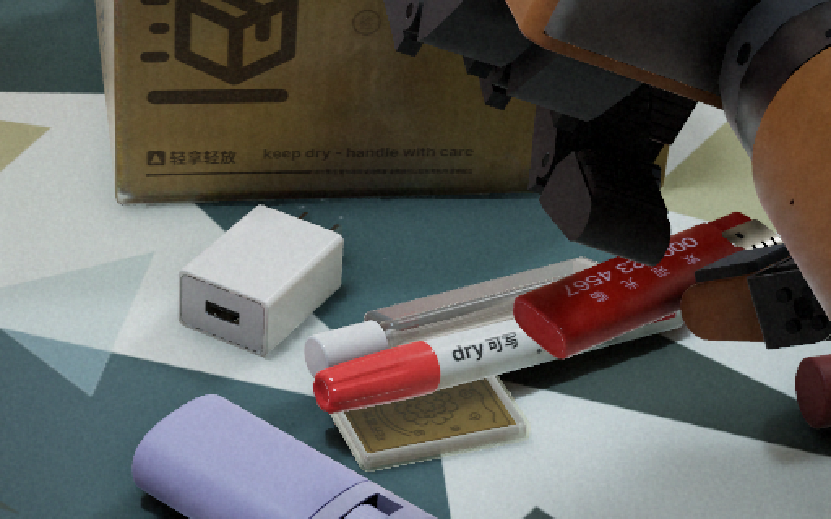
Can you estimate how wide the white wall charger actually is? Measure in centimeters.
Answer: around 5.4 centimetres
